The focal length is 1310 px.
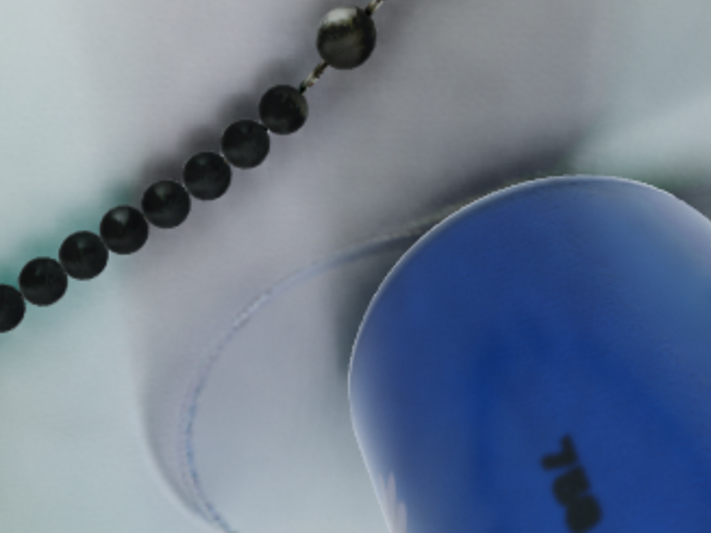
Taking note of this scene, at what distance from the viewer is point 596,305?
175 mm

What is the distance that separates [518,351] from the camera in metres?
0.175

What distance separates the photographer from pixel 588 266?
0.600 feet

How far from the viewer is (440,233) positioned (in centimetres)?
20.3

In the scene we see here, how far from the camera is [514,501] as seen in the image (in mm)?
160

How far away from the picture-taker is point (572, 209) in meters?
0.196

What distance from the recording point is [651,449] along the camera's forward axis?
15.2 centimetres

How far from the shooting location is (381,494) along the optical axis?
0.649 feet

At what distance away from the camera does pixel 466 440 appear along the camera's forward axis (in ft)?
0.565
